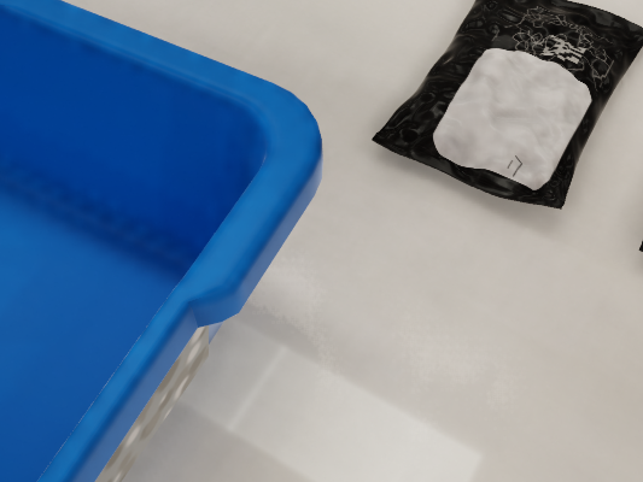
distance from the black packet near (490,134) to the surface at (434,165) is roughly 1.0 inches
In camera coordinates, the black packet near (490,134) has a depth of 12.7 inches.
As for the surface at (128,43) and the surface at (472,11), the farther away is the surface at (472,11).
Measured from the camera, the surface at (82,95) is 10.6 inches away.
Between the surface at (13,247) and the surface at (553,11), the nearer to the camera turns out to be the surface at (13,247).
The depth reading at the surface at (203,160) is 10.3 inches.
